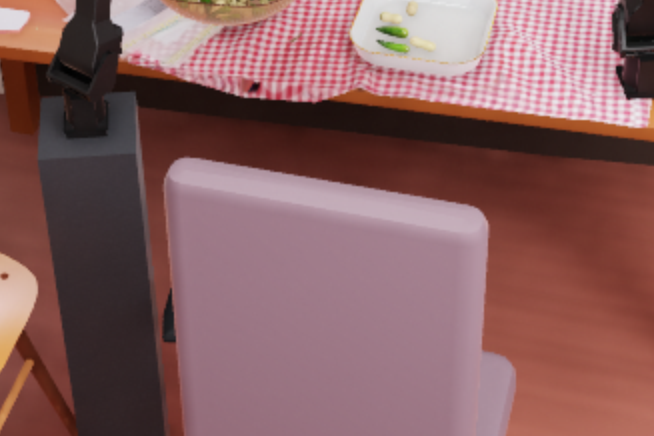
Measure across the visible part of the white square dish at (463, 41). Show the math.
Physical size ≈ 20.1 cm
Opposite edges: (356, 16), (489, 35)
Size in the image = √((489 − 356)² + (35 − 16)²) = 134 px
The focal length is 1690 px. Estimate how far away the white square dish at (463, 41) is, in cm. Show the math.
Distance = focal length × physical size / size in the image = 1690 × 20.1 / 134 = 253.5 cm
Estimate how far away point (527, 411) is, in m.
2.907
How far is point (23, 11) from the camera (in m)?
2.679
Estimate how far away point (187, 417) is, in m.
2.184
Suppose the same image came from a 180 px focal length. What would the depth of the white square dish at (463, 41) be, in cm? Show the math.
Distance = focal length × physical size / size in the image = 180 × 20.1 / 134 = 27.0 cm
